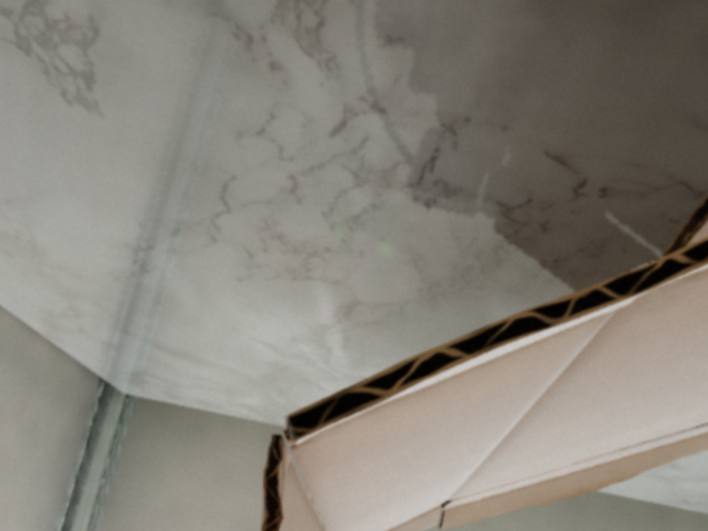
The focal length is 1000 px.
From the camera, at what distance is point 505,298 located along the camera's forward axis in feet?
1.286

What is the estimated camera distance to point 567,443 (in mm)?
303

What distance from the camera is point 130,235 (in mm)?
418

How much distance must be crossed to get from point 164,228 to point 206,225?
24 millimetres

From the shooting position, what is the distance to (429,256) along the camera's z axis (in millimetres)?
365

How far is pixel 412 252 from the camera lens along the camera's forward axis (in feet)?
1.198

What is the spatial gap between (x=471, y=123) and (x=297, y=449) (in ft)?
0.489

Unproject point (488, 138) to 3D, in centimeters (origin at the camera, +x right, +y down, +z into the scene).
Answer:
(3.6, -3.4, 26.9)

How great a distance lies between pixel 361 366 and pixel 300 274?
149mm

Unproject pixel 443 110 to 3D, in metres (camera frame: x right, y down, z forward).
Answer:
(0.023, -0.040, 0.259)

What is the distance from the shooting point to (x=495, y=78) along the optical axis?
23.9 cm

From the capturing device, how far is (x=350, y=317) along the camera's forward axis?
465 millimetres

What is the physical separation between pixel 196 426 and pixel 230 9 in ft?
2.313

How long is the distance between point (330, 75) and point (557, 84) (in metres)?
0.057

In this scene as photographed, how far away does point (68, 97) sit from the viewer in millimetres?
299

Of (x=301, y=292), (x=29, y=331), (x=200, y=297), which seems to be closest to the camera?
(x=301, y=292)

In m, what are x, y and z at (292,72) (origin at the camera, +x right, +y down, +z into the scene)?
(-0.016, -0.049, 0.256)

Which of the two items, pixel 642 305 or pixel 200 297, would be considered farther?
pixel 200 297

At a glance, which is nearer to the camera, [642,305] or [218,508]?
[642,305]

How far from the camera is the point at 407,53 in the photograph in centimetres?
23.7

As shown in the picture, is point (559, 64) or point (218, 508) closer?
point (559, 64)

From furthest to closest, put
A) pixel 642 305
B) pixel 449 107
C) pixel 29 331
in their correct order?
pixel 29 331 > pixel 449 107 > pixel 642 305

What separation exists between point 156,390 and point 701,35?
646 mm
